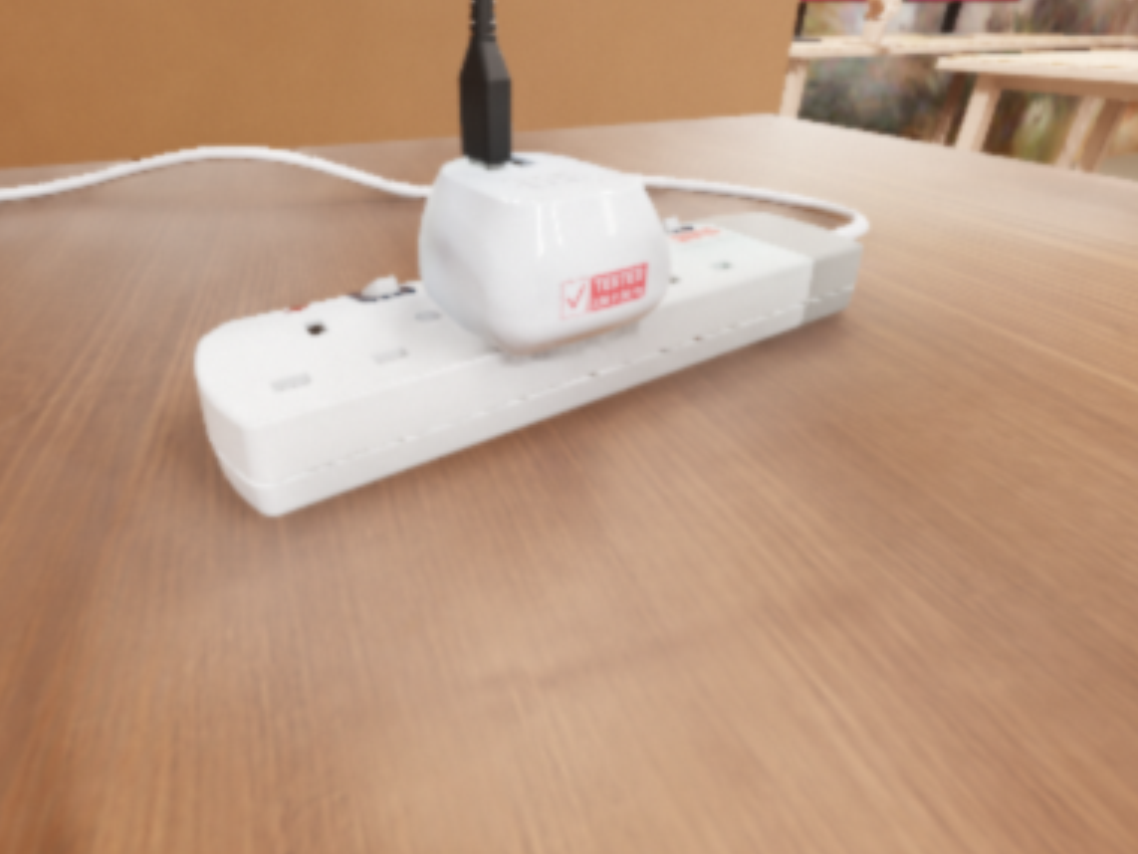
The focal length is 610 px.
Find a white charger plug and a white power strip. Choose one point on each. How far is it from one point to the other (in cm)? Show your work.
White charger plug: at (515, 267), depth ≈ 12.2 cm
White power strip: at (276, 401), depth ≈ 12.3 cm
Gap across the image ≈ 5.5 cm
Depth gap = 12.3 − 12.2 = 0.1 cm
Distance = √(gap across the image² + depth gap²) = √(5.5² + 0.1²) = 5.5 cm
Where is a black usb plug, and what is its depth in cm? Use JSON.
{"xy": [476, 85], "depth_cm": 14.1}
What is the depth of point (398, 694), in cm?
9.6
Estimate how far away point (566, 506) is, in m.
0.133
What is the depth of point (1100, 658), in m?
0.101
